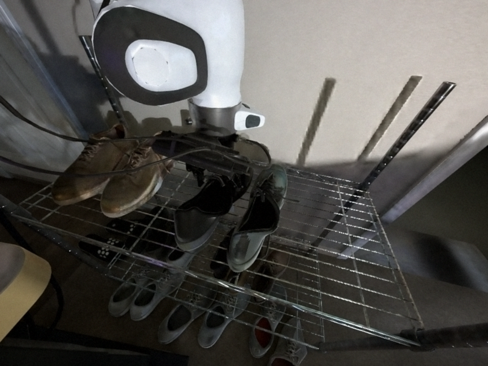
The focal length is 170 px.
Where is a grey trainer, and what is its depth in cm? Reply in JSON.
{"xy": [184, 313], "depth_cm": 71.2}
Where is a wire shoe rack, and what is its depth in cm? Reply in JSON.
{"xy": [387, 340], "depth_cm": 33.1}
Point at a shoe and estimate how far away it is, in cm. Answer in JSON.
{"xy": [240, 256], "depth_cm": 29.7}
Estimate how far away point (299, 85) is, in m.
0.453
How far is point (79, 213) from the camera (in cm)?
106.2
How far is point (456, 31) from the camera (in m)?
0.332
